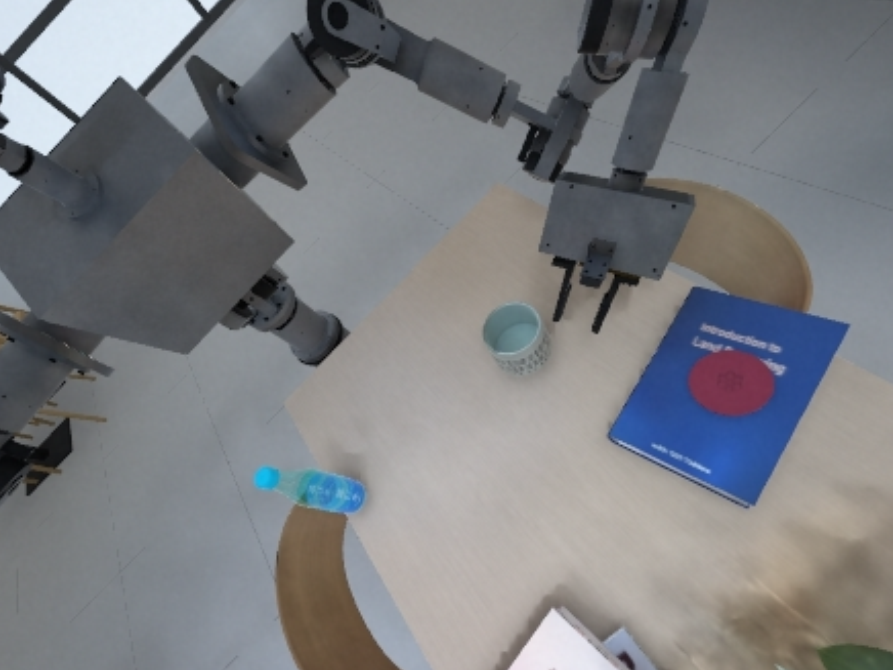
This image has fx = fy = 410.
the dark red round coaster/the water bottle at <304, 484> farther from lens ... water bottle
range to the blue book at <672, 421> (m) ... 0.532
the blue book at <672, 421> estimated length (m) ... 0.257
the chair at <322, 621> depth (from camera) (m) ... 0.768
